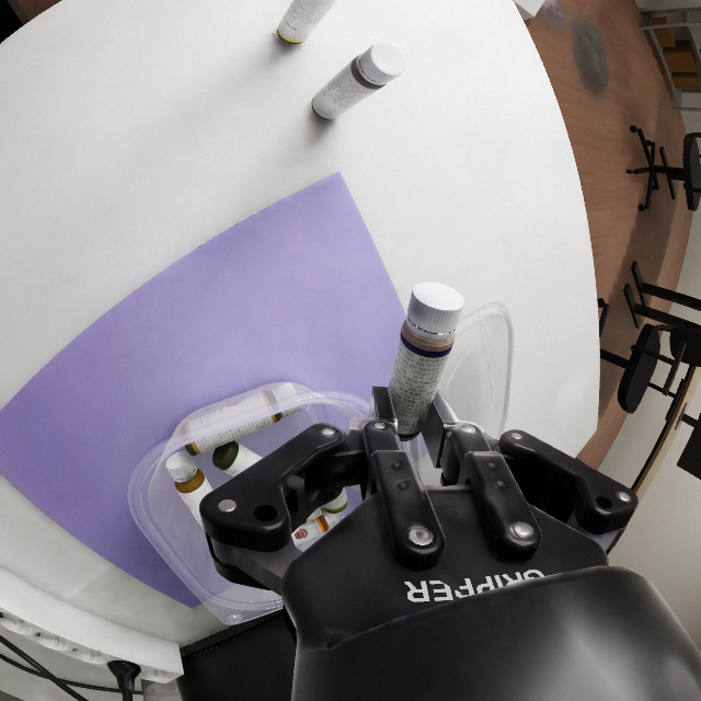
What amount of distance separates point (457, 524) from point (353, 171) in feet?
0.703

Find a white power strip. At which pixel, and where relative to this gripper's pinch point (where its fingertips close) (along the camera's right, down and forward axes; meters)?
(78,635), offset (-0.287, 0.245, 0.009)

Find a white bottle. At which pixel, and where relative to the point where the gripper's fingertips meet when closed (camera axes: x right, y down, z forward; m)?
[406,376], offset (-0.004, -0.017, -0.028)

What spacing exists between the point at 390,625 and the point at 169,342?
19.9 centimetres

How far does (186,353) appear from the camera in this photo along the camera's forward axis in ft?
0.656

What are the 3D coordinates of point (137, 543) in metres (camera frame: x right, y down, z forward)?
(-0.174, 0.158, 0.218)

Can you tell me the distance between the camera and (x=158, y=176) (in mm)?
163

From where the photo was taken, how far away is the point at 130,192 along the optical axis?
15.8cm

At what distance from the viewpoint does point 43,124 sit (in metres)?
0.116

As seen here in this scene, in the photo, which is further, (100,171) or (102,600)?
(102,600)

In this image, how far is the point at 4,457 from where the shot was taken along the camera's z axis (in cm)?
15.2

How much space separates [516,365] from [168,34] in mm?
426

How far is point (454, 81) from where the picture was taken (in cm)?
22.0

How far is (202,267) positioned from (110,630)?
378 mm

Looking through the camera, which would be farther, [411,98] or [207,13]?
[411,98]

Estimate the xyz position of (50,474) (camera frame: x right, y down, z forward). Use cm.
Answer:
(-21.4, 8.9, 17.3)

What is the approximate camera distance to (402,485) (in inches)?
3.37

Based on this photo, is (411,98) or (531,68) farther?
(531,68)

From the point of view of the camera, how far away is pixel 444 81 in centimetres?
21.7
